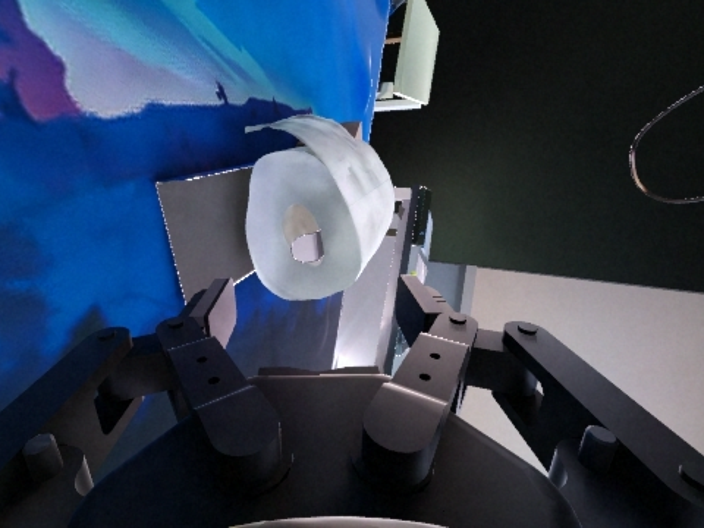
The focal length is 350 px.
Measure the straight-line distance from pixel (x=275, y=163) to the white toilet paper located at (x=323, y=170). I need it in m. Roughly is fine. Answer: ~0.04 m
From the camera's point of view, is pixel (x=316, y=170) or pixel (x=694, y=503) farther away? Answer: pixel (x=316, y=170)
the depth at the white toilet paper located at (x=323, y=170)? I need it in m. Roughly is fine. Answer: ~0.22 m
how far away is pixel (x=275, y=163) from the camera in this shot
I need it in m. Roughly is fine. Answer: ~0.23 m
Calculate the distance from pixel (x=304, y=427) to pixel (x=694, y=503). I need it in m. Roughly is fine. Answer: ~0.06 m
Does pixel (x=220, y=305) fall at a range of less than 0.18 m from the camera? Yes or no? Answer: yes
